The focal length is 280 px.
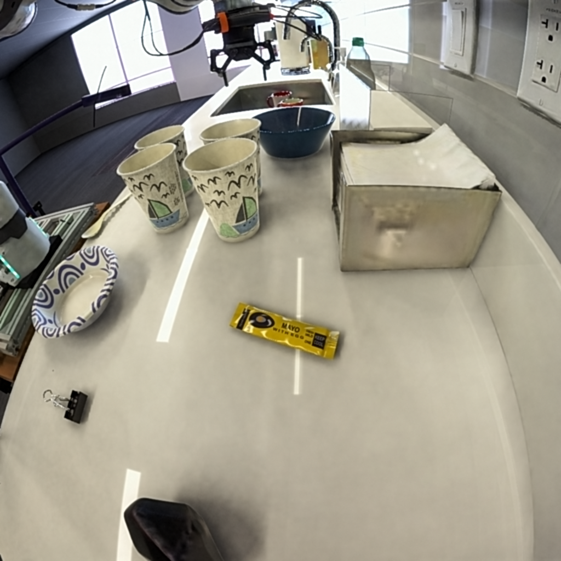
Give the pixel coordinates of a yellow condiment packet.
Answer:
[253, 319]

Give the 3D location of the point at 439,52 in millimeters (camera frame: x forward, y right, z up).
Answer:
(275, 235, 338)

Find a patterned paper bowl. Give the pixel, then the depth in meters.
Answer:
[57, 298], 0.320 meters

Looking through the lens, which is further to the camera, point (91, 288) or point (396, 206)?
point (91, 288)

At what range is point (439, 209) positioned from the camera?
23.3cm

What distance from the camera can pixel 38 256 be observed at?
520 millimetres

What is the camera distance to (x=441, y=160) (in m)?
0.263

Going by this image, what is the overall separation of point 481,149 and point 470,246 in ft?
0.397

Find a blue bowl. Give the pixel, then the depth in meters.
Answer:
(281, 133), 0.436 meters

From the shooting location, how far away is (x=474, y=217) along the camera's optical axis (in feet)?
0.770

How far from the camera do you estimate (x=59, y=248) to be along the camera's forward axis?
1.919 feet

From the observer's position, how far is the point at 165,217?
1.216 ft

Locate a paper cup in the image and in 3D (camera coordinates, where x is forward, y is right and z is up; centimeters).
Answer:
(227, 175), at (27.5, -5.5, 10.9)

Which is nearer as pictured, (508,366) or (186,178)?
(508,366)

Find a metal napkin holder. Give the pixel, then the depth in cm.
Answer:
(454, 219), 24.0 cm

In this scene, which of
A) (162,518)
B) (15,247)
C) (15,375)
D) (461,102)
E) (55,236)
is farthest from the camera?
(55,236)

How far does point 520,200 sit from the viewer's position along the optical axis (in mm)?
199

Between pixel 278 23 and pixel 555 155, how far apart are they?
151.6cm

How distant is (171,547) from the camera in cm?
10.8

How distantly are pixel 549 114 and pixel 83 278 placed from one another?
22.61 inches

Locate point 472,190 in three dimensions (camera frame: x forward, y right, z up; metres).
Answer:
(0.212, 0.179, 0.084)

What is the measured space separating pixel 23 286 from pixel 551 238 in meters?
0.938
